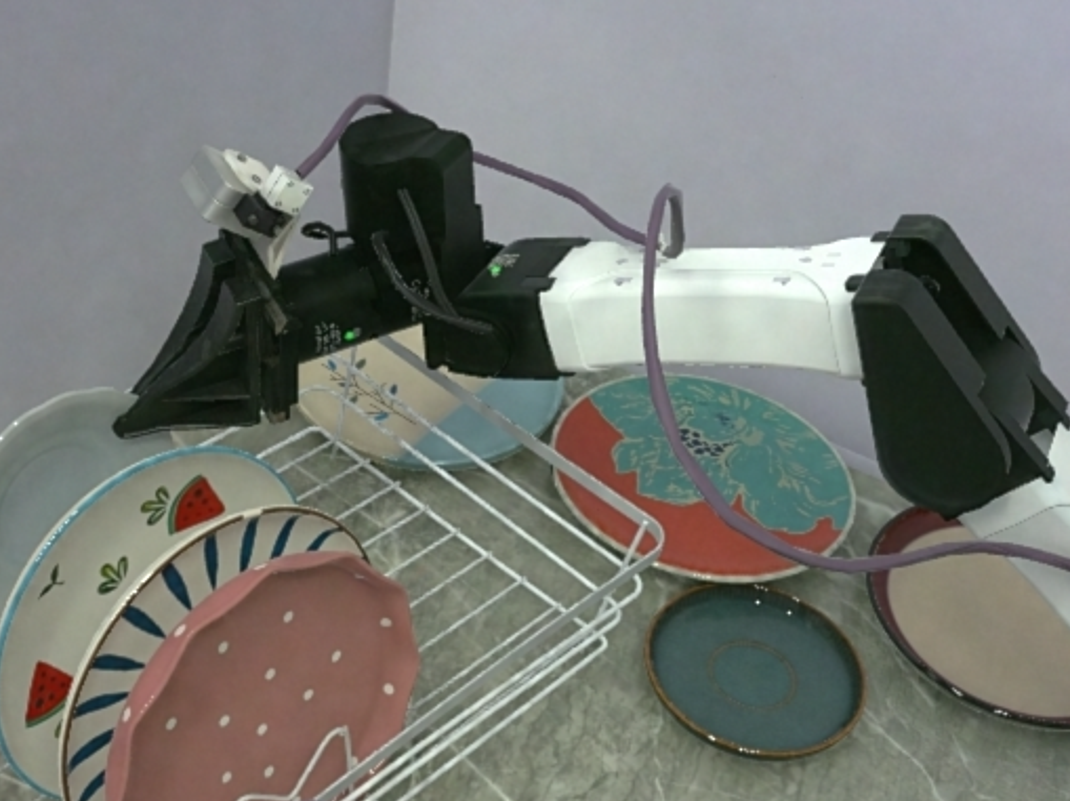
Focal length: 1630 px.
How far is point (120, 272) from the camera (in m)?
1.062
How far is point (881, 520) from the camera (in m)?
1.173
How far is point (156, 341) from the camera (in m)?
1.133
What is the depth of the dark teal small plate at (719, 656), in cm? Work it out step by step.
Physical span ≈ 14.1 cm
Opposite edges: (651, 620), (856, 723)
Apparent span = √((856 − 651)² + (723 − 620)²) = 229 px
Depth = focal length × physical span / apparent span = 1630 × 14.1 / 229 = 100.4 cm
